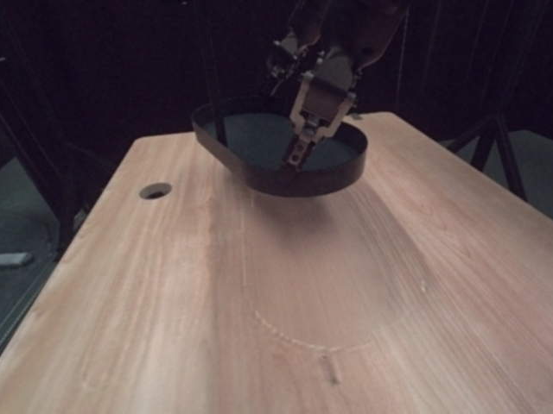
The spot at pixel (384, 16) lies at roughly 0.6 ft from the camera.
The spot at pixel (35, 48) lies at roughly 4.5 ft from the camera.
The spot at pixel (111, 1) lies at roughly 4.1 ft from the camera.
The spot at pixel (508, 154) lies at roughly 4.5 ft from the camera.
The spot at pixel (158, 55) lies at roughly 4.7 ft from the camera.
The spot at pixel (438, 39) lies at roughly 5.7 ft from the camera.
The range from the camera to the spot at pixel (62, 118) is 5.0 ft.
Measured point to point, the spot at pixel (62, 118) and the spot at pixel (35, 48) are 1.1 ft apart.
